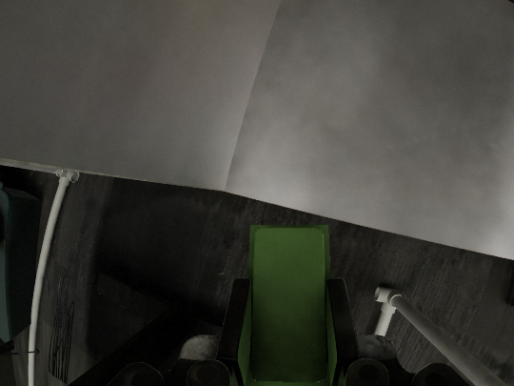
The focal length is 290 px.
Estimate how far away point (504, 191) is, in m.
0.219
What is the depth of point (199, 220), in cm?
78.4
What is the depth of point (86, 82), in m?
0.063
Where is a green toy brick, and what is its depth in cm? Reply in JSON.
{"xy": [287, 279], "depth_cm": 10.3}
